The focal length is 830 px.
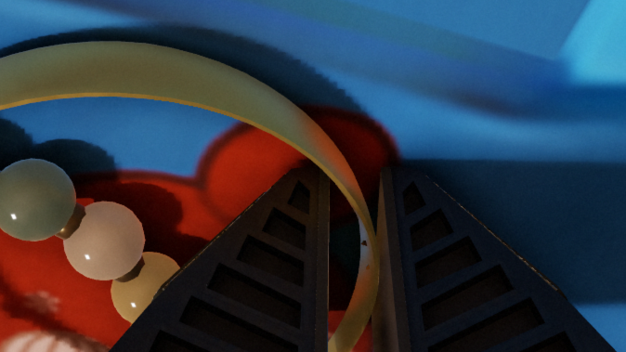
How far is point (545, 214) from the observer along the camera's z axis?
0.100 m

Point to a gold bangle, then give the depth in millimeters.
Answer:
(158, 72), 79 millimeters

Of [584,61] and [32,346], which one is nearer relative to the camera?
[584,61]

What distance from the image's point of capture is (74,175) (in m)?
0.097

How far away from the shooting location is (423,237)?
8.8 cm

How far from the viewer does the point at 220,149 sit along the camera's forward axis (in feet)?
0.308

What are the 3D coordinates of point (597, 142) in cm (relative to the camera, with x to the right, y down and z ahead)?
(3.2, -0.4, 9.3)

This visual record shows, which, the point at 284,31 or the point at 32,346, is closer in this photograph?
the point at 284,31

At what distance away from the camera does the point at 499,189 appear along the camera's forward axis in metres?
0.098

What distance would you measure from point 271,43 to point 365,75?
0.034 ft

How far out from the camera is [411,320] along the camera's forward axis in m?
0.078

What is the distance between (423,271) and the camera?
84 millimetres

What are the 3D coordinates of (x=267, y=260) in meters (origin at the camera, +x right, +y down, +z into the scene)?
(-0.005, 0.009, 0.085)

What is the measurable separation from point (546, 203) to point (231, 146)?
0.125ft

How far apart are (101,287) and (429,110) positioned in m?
0.050

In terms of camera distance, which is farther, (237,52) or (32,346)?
(32,346)

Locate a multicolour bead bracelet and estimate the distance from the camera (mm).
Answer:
(95, 249), 92 mm

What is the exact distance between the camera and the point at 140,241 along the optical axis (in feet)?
0.314

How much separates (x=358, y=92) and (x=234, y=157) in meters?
0.017
